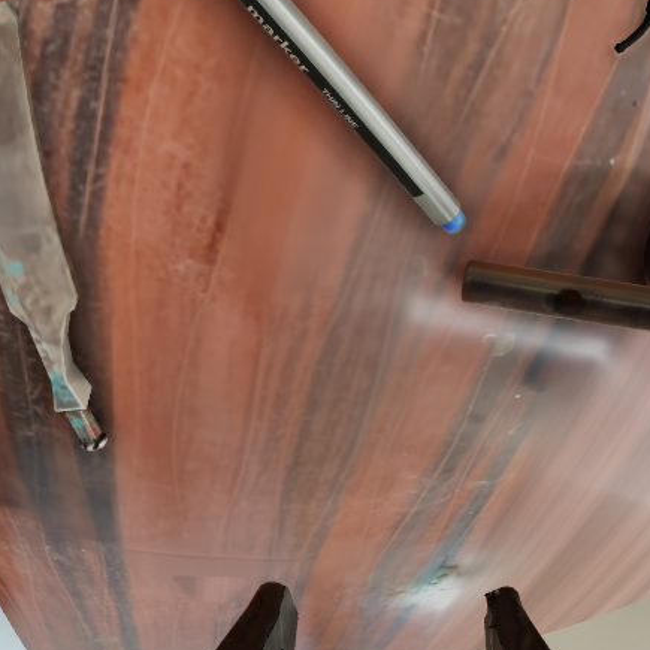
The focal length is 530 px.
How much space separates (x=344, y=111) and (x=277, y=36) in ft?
0.091

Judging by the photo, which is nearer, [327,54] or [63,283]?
[327,54]

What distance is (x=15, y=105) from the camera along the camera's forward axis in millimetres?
123

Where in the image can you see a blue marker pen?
(344, 81)

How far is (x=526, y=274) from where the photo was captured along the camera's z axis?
0.161m

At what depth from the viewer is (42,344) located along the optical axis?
0.162 meters

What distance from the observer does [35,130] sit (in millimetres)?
129

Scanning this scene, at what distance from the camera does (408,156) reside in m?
0.142

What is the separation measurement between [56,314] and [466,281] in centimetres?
13.6

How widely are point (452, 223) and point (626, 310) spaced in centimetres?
6.4

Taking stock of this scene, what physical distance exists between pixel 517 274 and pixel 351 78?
82 millimetres

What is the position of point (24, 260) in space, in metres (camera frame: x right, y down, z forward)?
(-0.095, -0.016, 0.147)

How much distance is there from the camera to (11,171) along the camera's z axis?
5.24 inches

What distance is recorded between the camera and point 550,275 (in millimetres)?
159

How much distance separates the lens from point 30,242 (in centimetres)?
14.6

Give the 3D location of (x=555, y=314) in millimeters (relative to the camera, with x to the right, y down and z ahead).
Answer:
(75, -2, 160)

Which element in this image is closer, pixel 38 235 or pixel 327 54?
pixel 327 54
